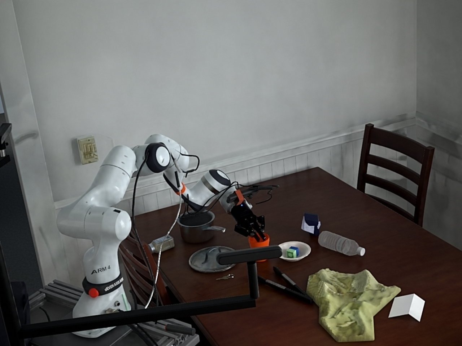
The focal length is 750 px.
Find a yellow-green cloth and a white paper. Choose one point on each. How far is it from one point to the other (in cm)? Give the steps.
Yellow-green cloth: at (341, 296), depth ≈ 257.8 cm
White paper: at (409, 306), depth ≈ 246.7 cm
Gap in the image plane ≈ 20.7 cm
Depth gap = 257.8 − 246.7 = 11.1 cm
Total distance = √(gap in the image plane² + depth gap²) = √(20.7² + 11.1²) = 23.5 cm
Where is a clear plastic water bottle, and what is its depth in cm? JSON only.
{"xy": [338, 246], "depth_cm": 284.8}
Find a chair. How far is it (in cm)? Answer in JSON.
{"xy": [399, 145], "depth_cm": 341.4}
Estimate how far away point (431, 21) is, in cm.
352.3
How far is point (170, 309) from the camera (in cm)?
195.6
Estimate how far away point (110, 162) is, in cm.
248.7
